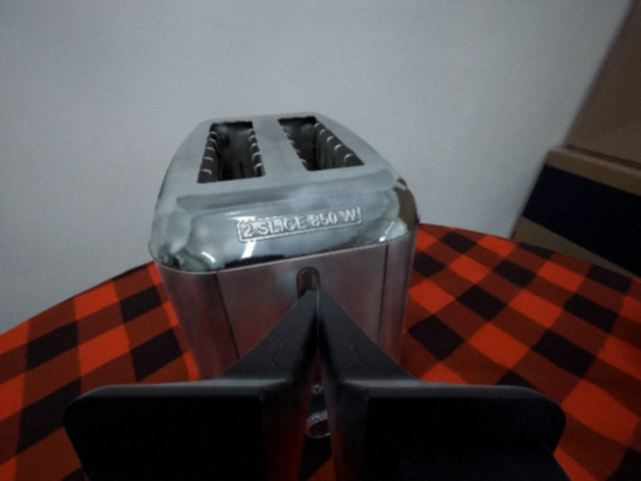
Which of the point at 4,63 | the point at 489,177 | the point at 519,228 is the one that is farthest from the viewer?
the point at 519,228

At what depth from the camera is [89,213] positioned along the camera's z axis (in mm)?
418

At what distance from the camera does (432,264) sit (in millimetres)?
377

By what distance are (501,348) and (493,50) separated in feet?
1.709

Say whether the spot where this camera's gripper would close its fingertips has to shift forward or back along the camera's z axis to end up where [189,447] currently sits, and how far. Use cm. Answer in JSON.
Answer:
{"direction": "back", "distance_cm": 7.2}

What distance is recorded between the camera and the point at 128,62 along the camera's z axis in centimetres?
34.3

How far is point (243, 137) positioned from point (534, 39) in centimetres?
60.3

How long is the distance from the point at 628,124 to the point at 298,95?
2.315 feet

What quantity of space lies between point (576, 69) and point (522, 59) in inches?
6.73

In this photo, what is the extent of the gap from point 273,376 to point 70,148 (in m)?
0.467

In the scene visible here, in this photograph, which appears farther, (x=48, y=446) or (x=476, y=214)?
(x=476, y=214)

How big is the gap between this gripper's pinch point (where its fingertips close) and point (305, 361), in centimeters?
3.7

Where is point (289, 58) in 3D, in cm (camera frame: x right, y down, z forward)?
(-4.4, -25.9, 40.1)

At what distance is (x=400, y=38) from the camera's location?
439 mm

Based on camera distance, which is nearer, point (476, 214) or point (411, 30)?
point (411, 30)

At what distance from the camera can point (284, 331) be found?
3.12 inches

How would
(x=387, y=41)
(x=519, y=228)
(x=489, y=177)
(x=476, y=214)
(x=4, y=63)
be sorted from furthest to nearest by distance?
(x=519, y=228)
(x=476, y=214)
(x=489, y=177)
(x=387, y=41)
(x=4, y=63)

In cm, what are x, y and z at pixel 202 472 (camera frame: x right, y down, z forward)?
(-1.8, 3.6, 4.3)

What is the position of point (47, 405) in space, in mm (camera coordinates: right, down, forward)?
(-230, 139, 237)

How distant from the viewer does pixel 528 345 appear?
276 millimetres

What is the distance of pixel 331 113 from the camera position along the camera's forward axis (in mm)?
464

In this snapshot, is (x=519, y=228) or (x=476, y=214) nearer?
(x=476, y=214)

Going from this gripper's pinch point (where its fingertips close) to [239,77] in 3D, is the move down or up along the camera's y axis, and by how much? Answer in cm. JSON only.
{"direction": "up", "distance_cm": 25.2}

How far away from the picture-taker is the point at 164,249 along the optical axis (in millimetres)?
122

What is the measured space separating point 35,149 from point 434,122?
0.621m

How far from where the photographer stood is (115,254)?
46.4 cm

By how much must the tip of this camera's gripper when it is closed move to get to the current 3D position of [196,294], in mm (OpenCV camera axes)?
(-55, -1, 14)
